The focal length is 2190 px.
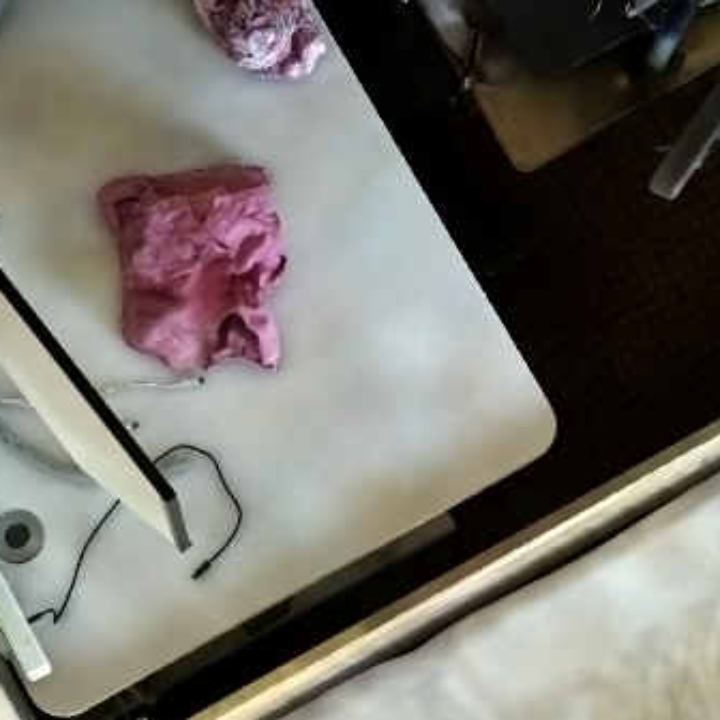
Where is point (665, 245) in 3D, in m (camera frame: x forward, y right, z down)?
(3.787, 0.528, -0.198)

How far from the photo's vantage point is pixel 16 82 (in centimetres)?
279.6

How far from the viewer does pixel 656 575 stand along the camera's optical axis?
298.6cm

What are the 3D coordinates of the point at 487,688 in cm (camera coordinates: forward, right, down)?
(293.2, 17.1, 44.0)

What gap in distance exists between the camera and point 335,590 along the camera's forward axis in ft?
11.702

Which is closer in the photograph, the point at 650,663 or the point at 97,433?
the point at 97,433

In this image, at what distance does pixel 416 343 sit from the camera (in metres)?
2.751

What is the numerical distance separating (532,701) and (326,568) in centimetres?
42.5

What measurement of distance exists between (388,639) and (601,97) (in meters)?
0.808

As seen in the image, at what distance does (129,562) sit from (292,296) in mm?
390

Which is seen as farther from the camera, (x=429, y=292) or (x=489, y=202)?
(x=489, y=202)

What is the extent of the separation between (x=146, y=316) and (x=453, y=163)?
1131 millimetres

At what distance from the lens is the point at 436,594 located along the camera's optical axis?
2.620 meters

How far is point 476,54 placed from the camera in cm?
301.8

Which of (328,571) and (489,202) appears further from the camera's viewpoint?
(489,202)

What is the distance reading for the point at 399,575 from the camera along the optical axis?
11.855 ft

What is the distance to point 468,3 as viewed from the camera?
3.063m
